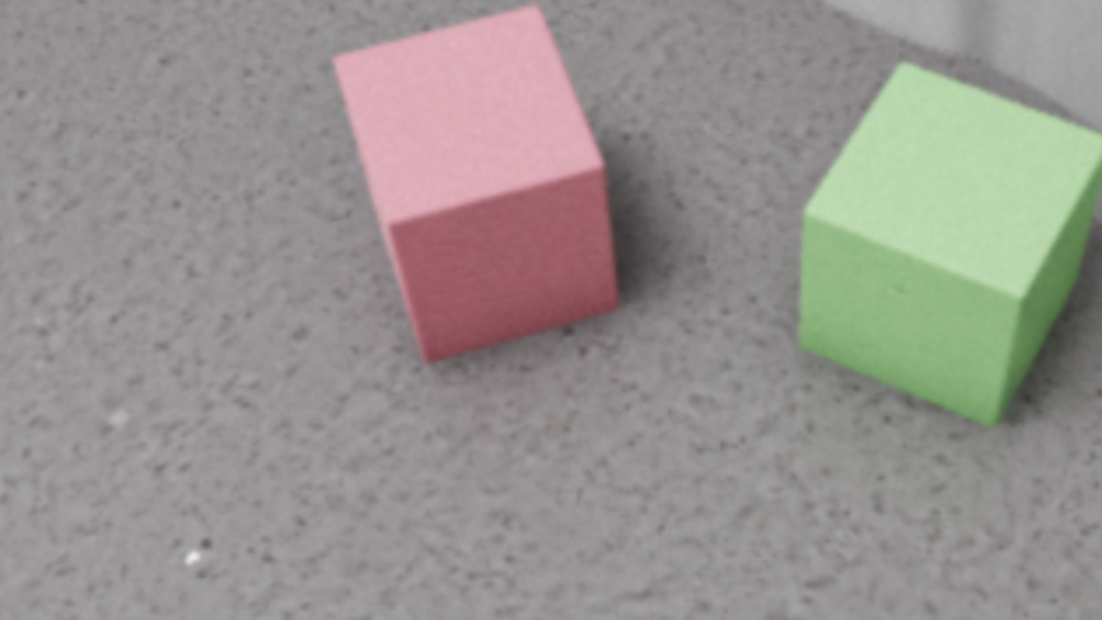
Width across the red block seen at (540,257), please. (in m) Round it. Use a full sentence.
Width-wise, the red block seen at (540,257) comes in at 0.05 meters.
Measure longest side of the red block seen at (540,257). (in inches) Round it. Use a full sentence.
Judging from the image, the red block seen at (540,257) is about 3 inches long.
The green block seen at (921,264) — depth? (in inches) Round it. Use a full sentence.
Relative to the camera, the green block seen at (921,264) sits at a depth of 15 inches.
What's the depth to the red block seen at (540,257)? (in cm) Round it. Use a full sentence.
The estimated depth of the red block seen at (540,257) from the camera is 42 centimeters.
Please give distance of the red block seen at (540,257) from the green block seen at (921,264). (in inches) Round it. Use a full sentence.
Taking depth into account, the red block seen at (540,257) and the green block seen at (921,264) are 4 inches apart.
